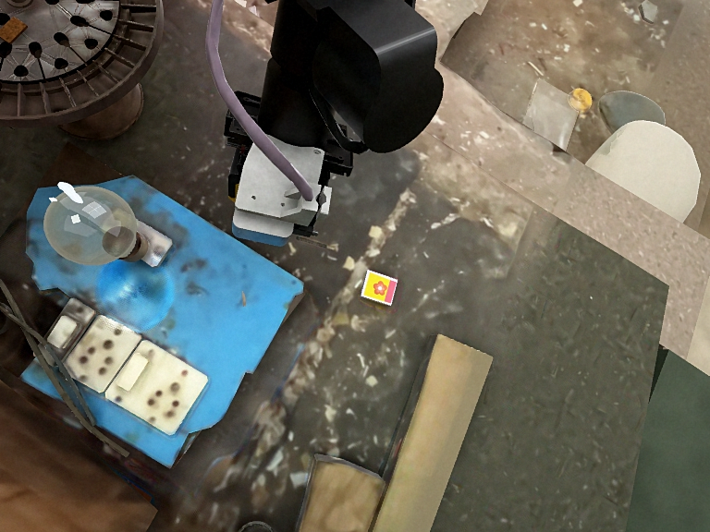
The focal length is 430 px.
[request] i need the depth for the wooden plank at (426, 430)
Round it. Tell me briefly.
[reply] 41 cm, roughly.
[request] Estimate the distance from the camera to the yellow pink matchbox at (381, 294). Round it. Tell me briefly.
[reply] Around 44 cm.
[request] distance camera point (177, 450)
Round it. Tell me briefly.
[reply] Approximately 35 cm.
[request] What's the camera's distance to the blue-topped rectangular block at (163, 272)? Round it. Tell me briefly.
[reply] About 37 cm from the camera.
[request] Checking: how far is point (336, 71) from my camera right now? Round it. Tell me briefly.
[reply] I'd say 24 cm.
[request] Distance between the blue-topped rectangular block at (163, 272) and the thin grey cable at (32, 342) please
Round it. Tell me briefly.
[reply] They're about 10 cm apart.
